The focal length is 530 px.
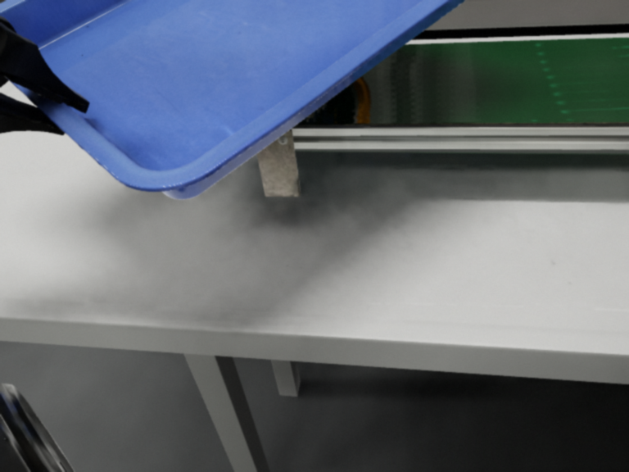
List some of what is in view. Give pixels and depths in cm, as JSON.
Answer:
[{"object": "conveyor belt", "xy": [272, 165], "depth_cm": 44.5}]

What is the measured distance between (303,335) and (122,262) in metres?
0.17

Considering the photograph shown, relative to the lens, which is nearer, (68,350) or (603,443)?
(603,443)

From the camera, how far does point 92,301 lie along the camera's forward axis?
39.3 cm

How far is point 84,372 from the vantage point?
1259 mm

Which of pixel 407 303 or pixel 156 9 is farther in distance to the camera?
pixel 156 9

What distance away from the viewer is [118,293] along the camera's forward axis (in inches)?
15.64

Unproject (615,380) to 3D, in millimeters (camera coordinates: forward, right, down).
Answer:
(336, 189, 91)

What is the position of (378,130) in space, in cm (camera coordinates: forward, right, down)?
(41.0, 4.9, -8.1)

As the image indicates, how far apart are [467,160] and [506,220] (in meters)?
0.09

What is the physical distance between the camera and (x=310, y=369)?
3.964ft

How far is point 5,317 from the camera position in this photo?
38.9 centimetres

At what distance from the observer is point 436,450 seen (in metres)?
1.04

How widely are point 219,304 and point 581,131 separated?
11.33 inches

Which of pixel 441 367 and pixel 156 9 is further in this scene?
pixel 156 9

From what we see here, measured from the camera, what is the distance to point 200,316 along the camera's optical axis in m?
0.37

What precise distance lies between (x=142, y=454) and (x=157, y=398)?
127 millimetres

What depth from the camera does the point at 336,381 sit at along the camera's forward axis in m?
1.18
